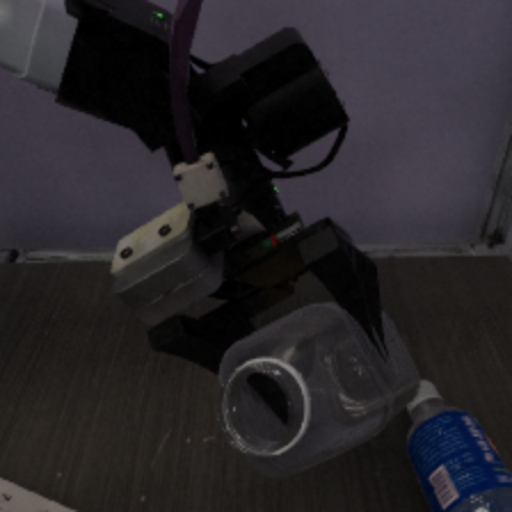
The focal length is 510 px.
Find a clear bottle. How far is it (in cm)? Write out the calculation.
Location: (357, 385)
Edges: (278, 320), (344, 452)
Size in pixels = √((344 − 278)² + (452 − 320)²) = 148 px
Physical size ≈ 7.1 cm
Distance from the camera = focal length × physical size / size in pixels = 510 × 7.1 / 148 = 24.5 cm
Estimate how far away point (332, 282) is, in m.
0.280
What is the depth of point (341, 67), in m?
0.611
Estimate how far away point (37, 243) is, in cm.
71.6
